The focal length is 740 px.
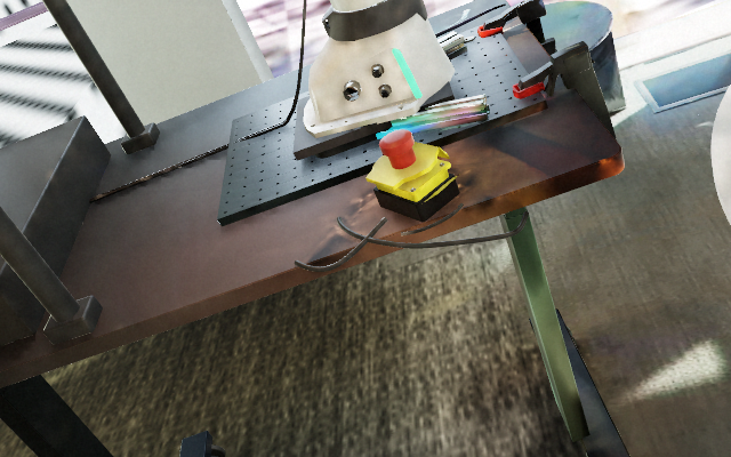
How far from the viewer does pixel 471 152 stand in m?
0.914

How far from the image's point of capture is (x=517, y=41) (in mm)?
1110

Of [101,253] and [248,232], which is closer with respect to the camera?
[248,232]

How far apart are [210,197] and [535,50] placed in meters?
0.516

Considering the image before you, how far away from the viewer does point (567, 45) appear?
2.150m

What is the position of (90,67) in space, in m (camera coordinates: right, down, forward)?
(-0.457, -0.267, 1.224)

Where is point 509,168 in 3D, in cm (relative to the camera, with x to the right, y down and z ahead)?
(16.8, -7.0, 85.7)

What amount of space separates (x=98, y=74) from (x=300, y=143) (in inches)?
17.47

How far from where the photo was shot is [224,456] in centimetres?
184.1

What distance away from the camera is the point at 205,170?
1.147 m

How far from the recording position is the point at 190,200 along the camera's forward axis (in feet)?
3.560

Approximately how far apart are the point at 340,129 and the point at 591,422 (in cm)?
82.9

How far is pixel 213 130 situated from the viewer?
126.0 centimetres

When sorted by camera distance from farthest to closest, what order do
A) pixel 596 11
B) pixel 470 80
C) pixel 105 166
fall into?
pixel 596 11, pixel 105 166, pixel 470 80

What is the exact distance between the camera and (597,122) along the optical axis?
0.866 m

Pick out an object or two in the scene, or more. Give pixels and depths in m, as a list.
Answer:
- stop button (412, 193): 0.810 m

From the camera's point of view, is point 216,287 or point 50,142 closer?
point 216,287

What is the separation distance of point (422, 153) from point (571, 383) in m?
0.682
